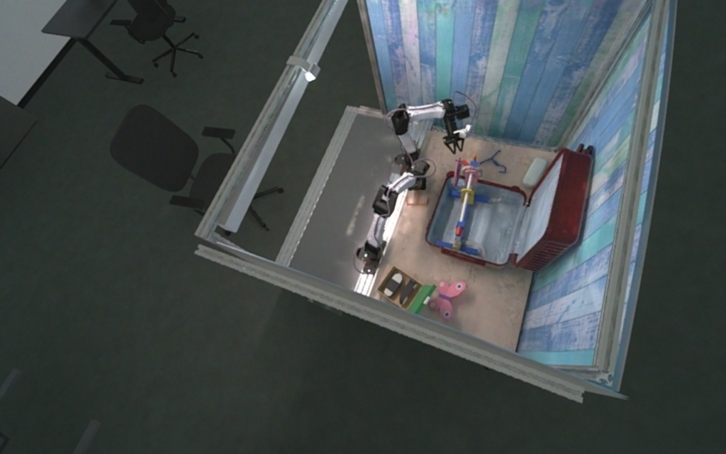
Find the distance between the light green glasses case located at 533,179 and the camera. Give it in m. The camera sees the light green glasses case located at 533,179 at a depth of 1.77 m.
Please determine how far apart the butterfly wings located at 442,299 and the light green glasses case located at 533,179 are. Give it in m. The distance separating the butterfly wings located at 442,299 and the light green glasses case located at 533,179 is roughly 0.79 m.
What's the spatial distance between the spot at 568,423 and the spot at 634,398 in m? As the crow flies, the spot at 568,423 to the spot at 634,398 is 0.42 m.
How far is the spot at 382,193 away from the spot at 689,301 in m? The segment joining the spot at 382,193 and the spot at 689,301 has a length of 2.15 m.
